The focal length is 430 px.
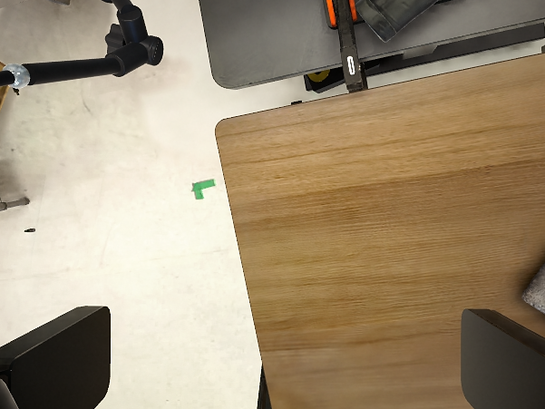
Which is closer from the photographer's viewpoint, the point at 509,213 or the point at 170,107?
the point at 509,213

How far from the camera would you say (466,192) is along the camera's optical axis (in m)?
0.480

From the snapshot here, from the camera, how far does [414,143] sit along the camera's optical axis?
48.4 centimetres

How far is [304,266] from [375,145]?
0.171 meters

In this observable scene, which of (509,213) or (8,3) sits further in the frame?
(8,3)

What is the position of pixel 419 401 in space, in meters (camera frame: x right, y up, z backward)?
(0.183, -0.244, -0.536)

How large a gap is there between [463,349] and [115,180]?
1394 millimetres

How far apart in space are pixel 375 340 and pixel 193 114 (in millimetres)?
938

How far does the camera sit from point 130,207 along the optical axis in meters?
1.389

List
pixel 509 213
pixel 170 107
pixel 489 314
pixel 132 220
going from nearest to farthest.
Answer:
pixel 489 314, pixel 509 213, pixel 170 107, pixel 132 220

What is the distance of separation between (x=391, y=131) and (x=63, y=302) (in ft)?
4.575

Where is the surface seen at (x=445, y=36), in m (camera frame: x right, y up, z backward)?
(0.184, 0.178, -0.452)

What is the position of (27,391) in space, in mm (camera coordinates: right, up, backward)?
(-41, -31, -75)

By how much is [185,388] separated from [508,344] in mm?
1531

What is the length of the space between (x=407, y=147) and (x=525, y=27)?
0.766 metres

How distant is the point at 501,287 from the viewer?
489 mm

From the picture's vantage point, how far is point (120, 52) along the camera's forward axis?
440 millimetres

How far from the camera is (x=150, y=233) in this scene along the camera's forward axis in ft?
4.556

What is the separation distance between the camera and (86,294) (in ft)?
4.873

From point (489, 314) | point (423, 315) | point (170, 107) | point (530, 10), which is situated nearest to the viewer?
point (489, 314)

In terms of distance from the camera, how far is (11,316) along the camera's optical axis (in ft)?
5.173

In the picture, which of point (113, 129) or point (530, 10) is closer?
point (530, 10)

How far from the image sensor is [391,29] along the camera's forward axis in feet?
1.371
